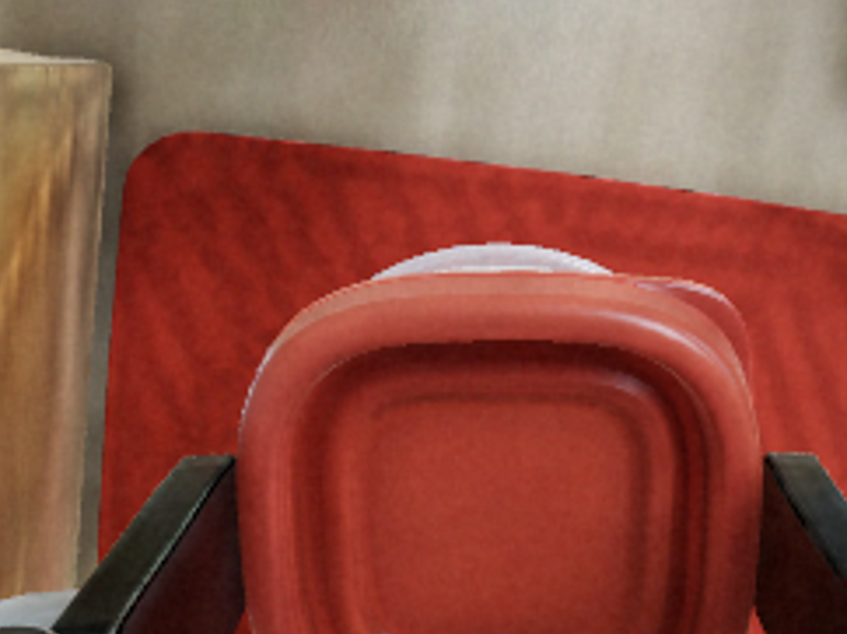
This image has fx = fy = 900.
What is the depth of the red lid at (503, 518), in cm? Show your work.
Actual size ≈ 6.5 cm
Edges: (238, 518), (759, 518)
Size in the image = 759 - 238 = 521 px
Distance = focal length · actual size / size in the image = 900 · 6.5 / 521 = 11.2 cm
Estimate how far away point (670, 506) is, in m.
0.116
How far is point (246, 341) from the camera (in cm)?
20.0
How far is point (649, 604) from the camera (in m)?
0.119
